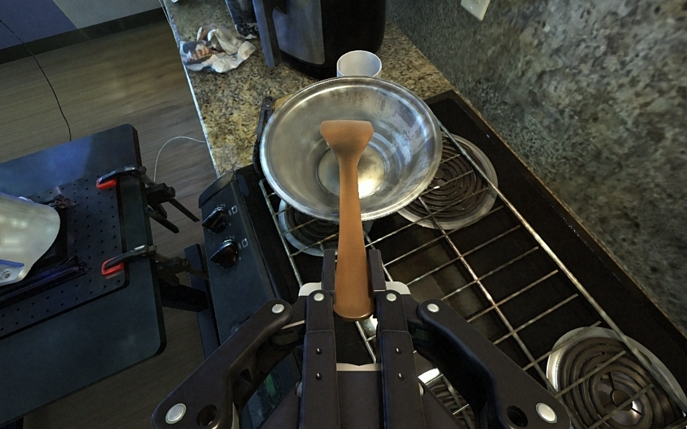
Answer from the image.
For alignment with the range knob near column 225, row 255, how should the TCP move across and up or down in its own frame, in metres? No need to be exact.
The gripper should go 0.22 m left and 0.18 m down.
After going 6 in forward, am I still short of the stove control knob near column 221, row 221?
yes
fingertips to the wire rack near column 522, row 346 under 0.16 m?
no
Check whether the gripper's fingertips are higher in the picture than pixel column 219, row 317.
Yes.
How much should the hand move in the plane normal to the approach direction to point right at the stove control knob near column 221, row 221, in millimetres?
The in-plane displacement from the gripper axis to the stove control knob near column 221, row 221 amounts to 244 mm left and 148 mm down.
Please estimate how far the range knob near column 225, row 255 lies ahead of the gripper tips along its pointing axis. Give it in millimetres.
The range knob near column 225, row 255 is 248 mm ahead.
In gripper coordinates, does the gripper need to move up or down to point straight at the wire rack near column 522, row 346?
Move down.
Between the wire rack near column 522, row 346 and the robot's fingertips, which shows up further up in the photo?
The robot's fingertips are further up in the photo.
